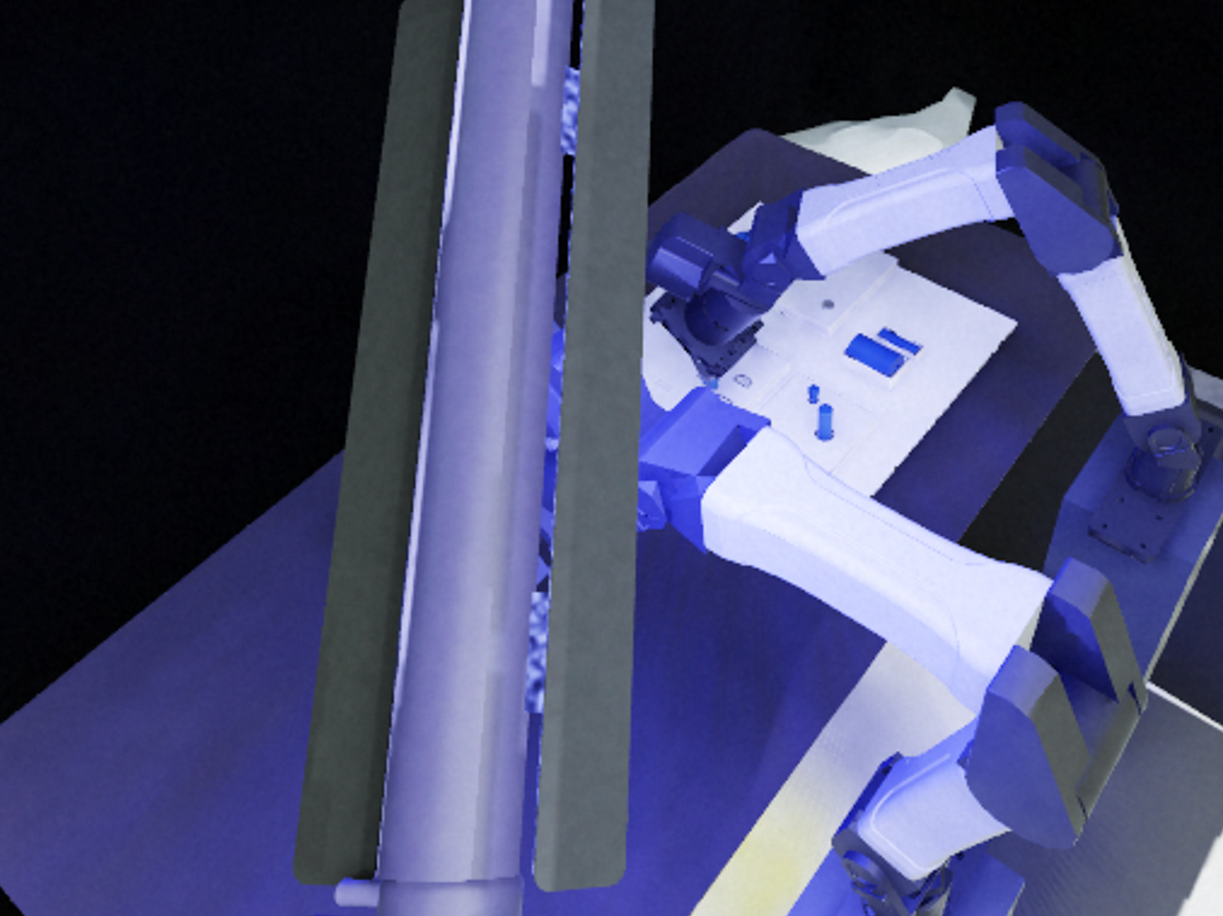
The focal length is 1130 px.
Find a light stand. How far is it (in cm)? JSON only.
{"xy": [453, 535], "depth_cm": 36.9}
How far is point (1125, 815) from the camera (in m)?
1.40
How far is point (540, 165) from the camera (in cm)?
42.3
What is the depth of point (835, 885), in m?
0.90
